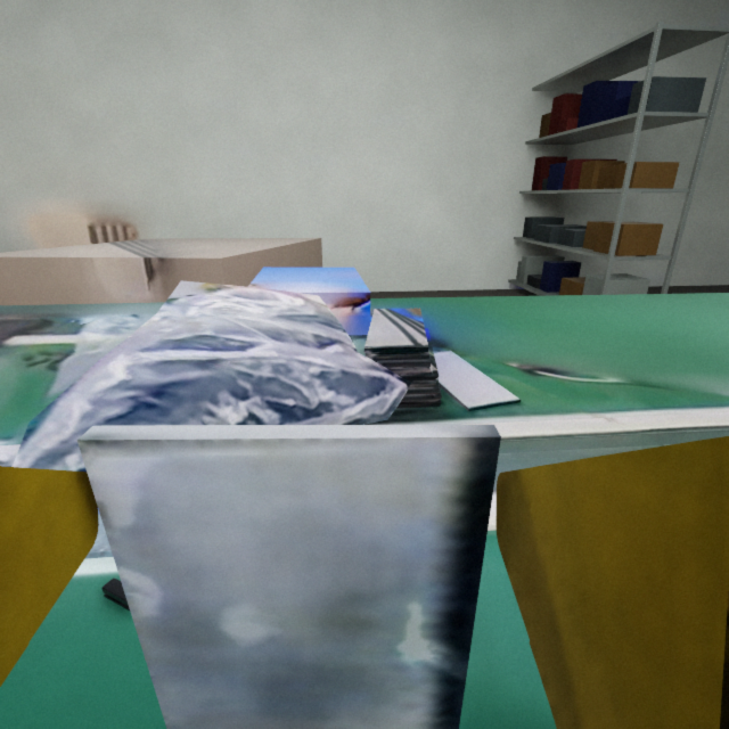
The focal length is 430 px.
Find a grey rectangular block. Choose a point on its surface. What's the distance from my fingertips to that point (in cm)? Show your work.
Where the fingertips would meet: at (297, 497), depth ≈ 8.8 cm
Grey rectangular block: at (345, 628), depth ≈ 9.9 cm
Forward = object depth − fingertip depth = 9.9 − 8.8 = 1.1 cm
Right of the fingertips ≈ 0.9 cm
Down from the fingertips ≈ 3.4 cm
Total distance = √(forward² + right² + down²) = √(1.1² + 0.9² + 3.4²) = 3.7 cm
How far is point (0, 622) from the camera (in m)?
0.06
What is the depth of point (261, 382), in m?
0.43
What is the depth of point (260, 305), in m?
0.63
